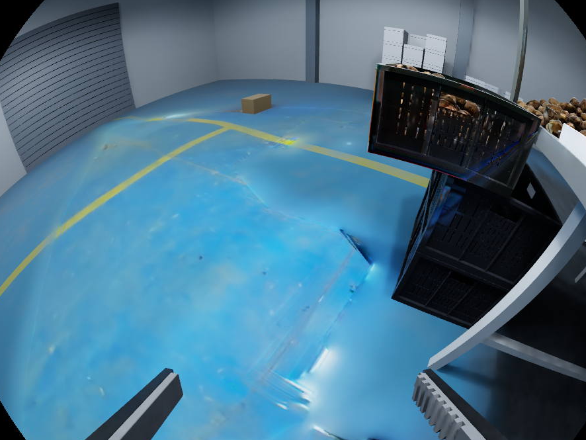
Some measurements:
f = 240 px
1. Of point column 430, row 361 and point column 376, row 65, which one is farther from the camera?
point column 430, row 361
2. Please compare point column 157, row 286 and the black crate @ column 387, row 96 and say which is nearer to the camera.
the black crate @ column 387, row 96
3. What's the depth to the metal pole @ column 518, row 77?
approx. 363 mm
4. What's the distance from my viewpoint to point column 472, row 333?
approx. 449 mm
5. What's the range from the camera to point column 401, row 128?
approx. 484 mm
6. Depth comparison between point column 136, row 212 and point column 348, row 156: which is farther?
point column 348, row 156
